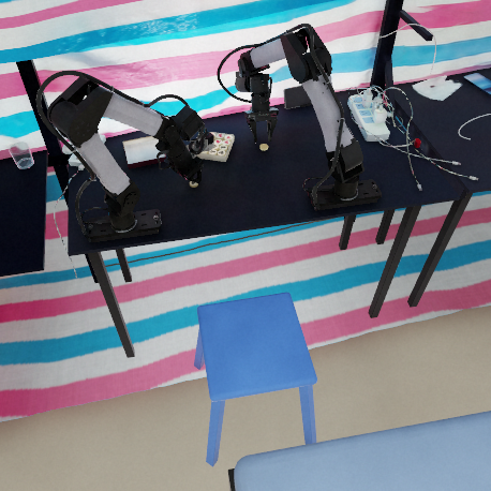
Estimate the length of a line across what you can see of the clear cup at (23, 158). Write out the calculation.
True size ≈ 8.9 cm
Endpoints: (16, 142), (28, 168)
Apparent size = √((28 − 16)² + (168 − 142)²) = 29 px
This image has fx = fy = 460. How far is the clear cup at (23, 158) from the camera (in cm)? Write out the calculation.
Distance from the camera = focal length × true size ÷ apparent size = 460 × 8.9 ÷ 29 = 141.2 cm
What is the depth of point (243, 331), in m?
1.37
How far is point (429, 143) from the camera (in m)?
1.50
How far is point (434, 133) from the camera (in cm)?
152.3
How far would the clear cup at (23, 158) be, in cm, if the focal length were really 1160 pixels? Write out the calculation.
Distance from the camera = focal length × true size ÷ apparent size = 1160 × 8.9 ÷ 29 = 356.0 cm
